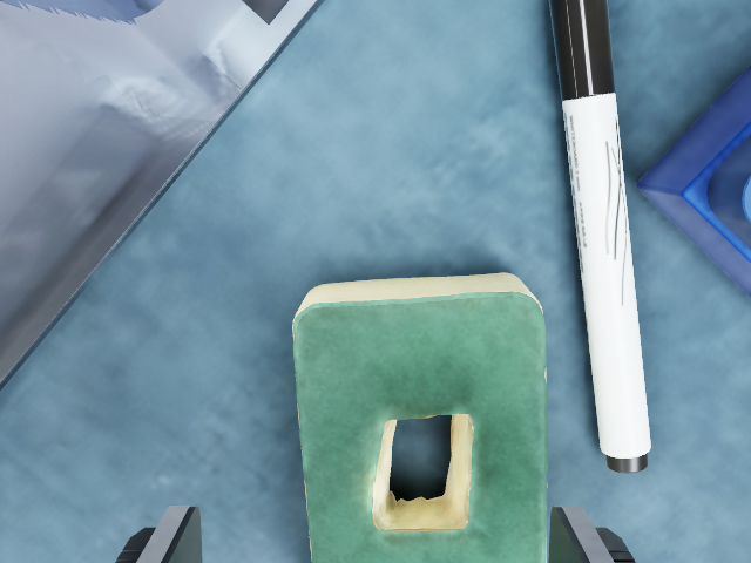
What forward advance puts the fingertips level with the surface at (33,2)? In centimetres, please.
22.7 centimetres
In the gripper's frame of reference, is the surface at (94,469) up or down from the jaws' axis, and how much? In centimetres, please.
1.2 centimetres down
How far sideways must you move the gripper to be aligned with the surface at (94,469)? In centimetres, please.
9.4 centimetres left
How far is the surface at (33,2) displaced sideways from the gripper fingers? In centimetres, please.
17.1 centimetres left
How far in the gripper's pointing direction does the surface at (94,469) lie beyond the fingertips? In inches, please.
2.5 inches
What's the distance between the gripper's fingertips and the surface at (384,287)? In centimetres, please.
7.1 centimetres
